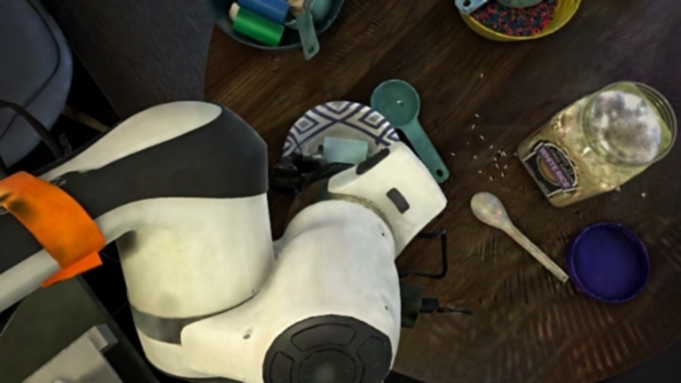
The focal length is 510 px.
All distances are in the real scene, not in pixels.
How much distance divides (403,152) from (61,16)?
136.6cm

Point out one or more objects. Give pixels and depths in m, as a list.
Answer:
- blue lid [611, 253]: 0.648 m
- yellow bowl [565, 9]: 0.664 m
- teal measuring cup [321, 7]: 0.635 m
- green cylinder [248, 25]: 0.636 m
- light spoon [480, 204]: 0.648 m
- jar [590, 160]: 0.542 m

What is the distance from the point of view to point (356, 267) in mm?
299

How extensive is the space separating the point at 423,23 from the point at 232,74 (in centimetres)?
26.8

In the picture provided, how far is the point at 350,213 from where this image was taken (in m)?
0.36

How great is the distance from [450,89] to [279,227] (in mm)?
291

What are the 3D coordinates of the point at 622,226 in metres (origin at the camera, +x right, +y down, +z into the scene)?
(0.351, 0.044, 0.639)

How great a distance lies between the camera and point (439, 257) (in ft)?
2.11

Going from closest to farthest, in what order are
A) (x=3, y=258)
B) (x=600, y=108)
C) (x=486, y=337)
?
(x=3, y=258), (x=600, y=108), (x=486, y=337)

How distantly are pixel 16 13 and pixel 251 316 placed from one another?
1.47m

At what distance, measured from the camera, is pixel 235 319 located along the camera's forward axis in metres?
0.30

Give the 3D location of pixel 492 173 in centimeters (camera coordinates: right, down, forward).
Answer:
(19.7, -2.4, 66.6)

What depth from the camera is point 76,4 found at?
1404mm

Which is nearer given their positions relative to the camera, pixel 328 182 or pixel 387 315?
pixel 387 315

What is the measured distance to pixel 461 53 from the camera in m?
0.70

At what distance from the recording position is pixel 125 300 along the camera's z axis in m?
1.56

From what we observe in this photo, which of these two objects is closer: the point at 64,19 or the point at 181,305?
the point at 181,305

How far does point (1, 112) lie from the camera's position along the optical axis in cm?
131.8
